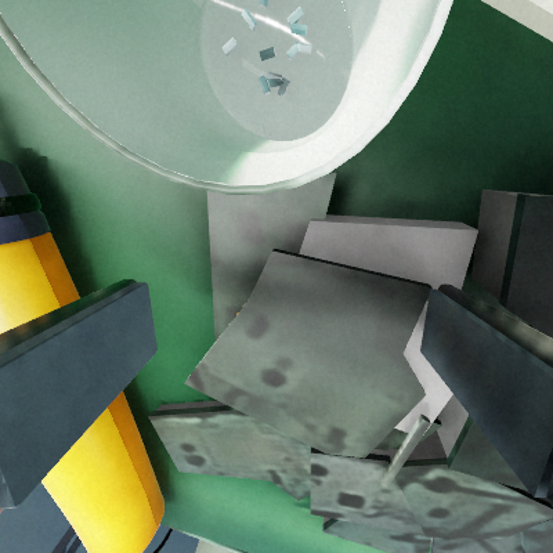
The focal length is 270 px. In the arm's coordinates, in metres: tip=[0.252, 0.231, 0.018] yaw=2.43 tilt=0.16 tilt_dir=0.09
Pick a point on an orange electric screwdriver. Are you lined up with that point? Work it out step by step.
Orange electric screwdriver: pixel (11, 250)
Going straight down, the gripper lands at: (295, 301)
Error right in the picture ≈ -0.086 m
Error up in the picture ≈ 0.014 m
Picture right, in the arm's axes = (cos(yaw), sin(yaw)) = (cos(2.43), sin(2.43)) = (-0.757, 0.653)
Picture up, in the arm's axes = (-sin(yaw), cos(yaw)) = (-0.653, -0.757)
Move = error right * picture right + error up * picture up = -0.086 * (-0.757, 0.653) + 0.014 * (-0.653, -0.757) = (0.056, -0.067) m
Goal = tip + move = (0.252, 0.231) + (0.056, -0.067) = (0.308, 0.164) m
Length of the move = sqrt(0.056^2 + (-0.067)^2) = 0.087 m
Lined up (within 0.02 m)? 0.087 >= 0.02, so no
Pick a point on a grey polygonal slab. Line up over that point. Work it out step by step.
Grey polygonal slab: pixel (333, 383)
Going straight down, the gripper lands at: (295, 301)
Error right in the picture ≈ 0.015 m
Error up in the picture ≈ -0.034 m
Picture right, in the arm's axes = (cos(yaw), sin(yaw)) = (cos(2.43), sin(2.43)) = (-0.757, 0.653)
Picture up, in the arm's axes = (-sin(yaw), cos(yaw)) = (-0.653, -0.757)
Move = error right * picture right + error up * picture up = 0.015 * (-0.757, 0.653) + (-0.034) * (-0.653, -0.757) = (0.011, 0.036) m
Goal = tip + move = (0.252, 0.231) + (0.011, 0.036) = (0.263, 0.267) m
Length of the move = sqrt(0.011^2 + 0.036^2) = 0.038 m
Lined up already (within 0.02 m)? 0.038 >= 0.02, so no
